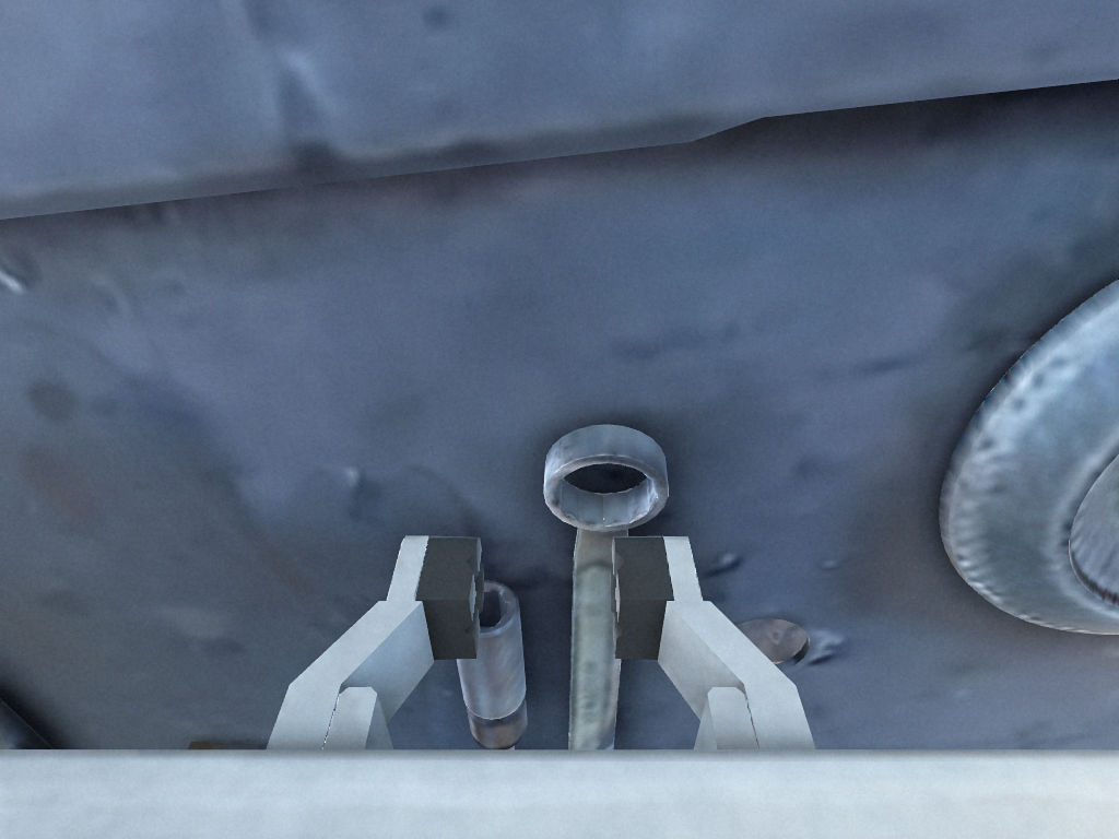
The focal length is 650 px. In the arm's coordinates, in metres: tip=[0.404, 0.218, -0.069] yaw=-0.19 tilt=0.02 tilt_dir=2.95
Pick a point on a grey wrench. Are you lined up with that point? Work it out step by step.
Grey wrench: pixel (576, 505)
Spot straight below the gripper: (548, 512)
Offset right in the picture ≈ 0.006 m
Offset up in the picture ≈ 0.008 m
Picture right, in the arm's axes = (cos(yaw), sin(yaw)) = (cos(-0.19), sin(-0.19)) = (0.982, -0.189)
Picture up, in the arm's axes = (-sin(yaw), cos(yaw)) = (0.189, 0.982)
Move = offset right × picture right + offset up × picture up = 0.006 × (0.982, -0.189) + 0.008 × (0.189, 0.982) = (0.007, 0.007) m
Goal = tip + move = (0.404, 0.218) + (0.007, 0.007) = (0.411, 0.225) m
Distance to move = √(0.007² + 0.007²) = 0.010 m
Lined up (within 0.02 m)? 0.010 < 0.02, so yes
